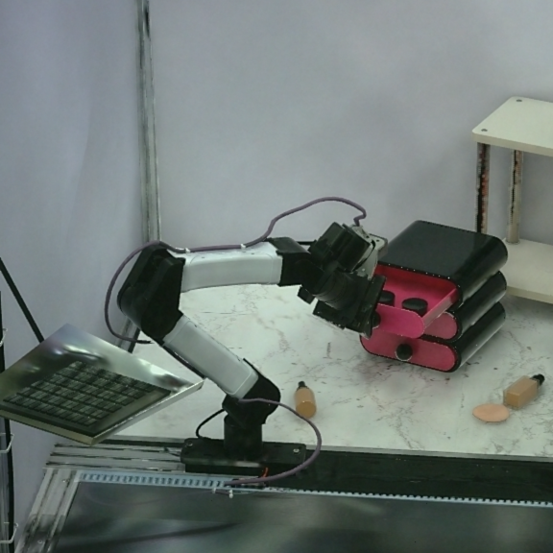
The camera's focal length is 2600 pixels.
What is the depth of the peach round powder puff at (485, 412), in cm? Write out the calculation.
Real span ≈ 6.3 cm
Edges: (472, 412), (509, 412)
Apparent span = 509 - 472 = 37 px
Distance from the camera = focal length * real span / apparent span = 2600 * 6.3 / 37 = 442.7 cm
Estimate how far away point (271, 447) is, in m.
4.220
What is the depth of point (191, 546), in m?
3.987
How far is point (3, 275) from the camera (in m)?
3.677
